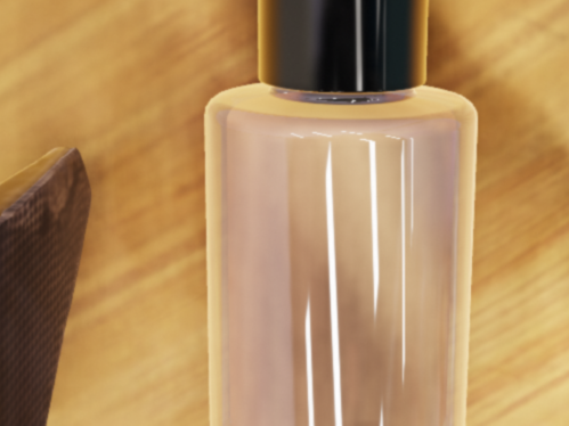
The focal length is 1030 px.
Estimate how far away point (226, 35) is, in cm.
15.6
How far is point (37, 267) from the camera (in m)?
0.127
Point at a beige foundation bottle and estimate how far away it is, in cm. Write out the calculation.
Location: (287, 218)
Endpoints: (205, 191), (474, 191)
Apparent span = 474 − 205 = 269 px
Real span ≈ 3.5 cm
Depth = focal length × real span ÷ apparent span = 1030 × 3.5 ÷ 269 = 13.4 cm
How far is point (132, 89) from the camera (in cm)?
15.7
